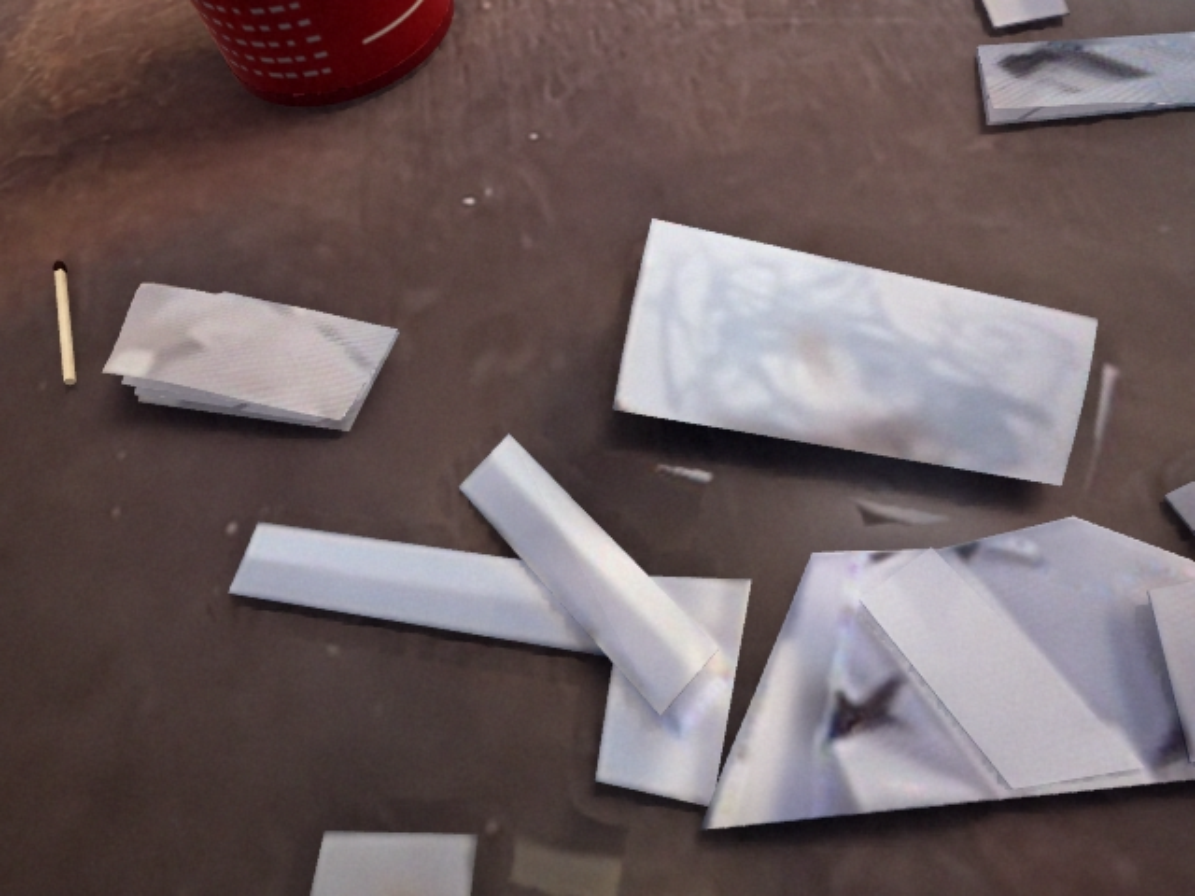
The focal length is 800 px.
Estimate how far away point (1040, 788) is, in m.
0.111
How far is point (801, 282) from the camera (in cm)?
14.8
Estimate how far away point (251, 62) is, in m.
0.200
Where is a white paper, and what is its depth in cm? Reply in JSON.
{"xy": [923, 391], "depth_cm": 13.5}
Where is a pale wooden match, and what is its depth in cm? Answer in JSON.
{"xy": [60, 288], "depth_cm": 18.7}
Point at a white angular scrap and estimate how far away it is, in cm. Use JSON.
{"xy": [1087, 585], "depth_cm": 12.5}
